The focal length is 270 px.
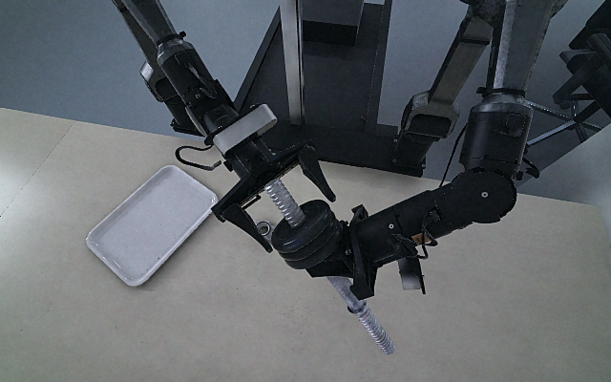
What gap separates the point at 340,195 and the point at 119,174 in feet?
1.924

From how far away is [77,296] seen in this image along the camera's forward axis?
571 millimetres

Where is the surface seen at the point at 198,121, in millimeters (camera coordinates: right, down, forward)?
(-156, -101, 390)

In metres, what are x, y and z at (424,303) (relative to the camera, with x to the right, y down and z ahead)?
(0.246, 0.232, 0.555)

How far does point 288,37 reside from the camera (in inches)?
20.70

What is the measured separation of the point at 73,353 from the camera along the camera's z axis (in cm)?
52.1

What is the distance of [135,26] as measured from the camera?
1.598 ft

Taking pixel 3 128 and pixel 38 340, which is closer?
pixel 38 340

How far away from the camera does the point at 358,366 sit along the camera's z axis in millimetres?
505

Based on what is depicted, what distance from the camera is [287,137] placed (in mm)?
723

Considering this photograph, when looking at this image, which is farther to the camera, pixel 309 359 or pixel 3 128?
pixel 3 128

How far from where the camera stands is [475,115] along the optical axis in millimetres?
289

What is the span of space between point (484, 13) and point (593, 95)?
1.675 meters

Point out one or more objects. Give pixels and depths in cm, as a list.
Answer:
- white tray (134, 235): 62.8 cm
- silver dumbbell bar (378, 336): 42.7 cm
- office chair (594, 65): 121.5 cm
- black plate (331, 241): 33.5 cm

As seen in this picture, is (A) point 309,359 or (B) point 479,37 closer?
(B) point 479,37

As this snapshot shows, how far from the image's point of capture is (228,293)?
56.9 centimetres

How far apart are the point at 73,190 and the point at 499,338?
1.036m

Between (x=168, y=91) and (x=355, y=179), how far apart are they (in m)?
0.495
